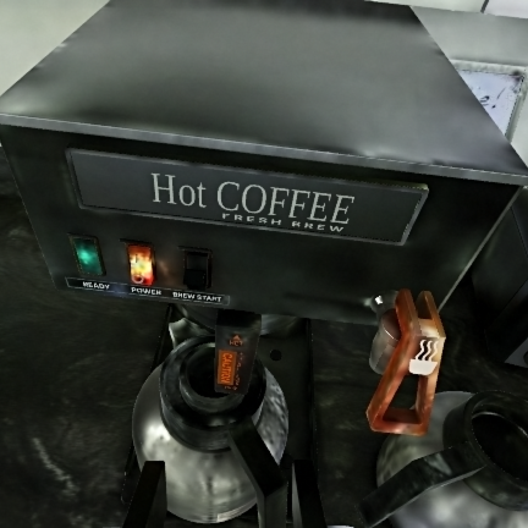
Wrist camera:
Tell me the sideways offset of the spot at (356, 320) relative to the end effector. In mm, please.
Right 69 mm
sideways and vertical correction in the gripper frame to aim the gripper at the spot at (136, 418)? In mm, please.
Left 104 mm, down 121 mm
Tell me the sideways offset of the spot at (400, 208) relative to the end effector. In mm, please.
Right 72 mm
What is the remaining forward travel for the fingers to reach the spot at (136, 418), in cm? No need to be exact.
Around 24 cm
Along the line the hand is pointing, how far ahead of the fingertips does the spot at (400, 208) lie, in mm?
Around 41 mm
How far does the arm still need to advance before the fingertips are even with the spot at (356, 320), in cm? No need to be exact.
Around 9 cm
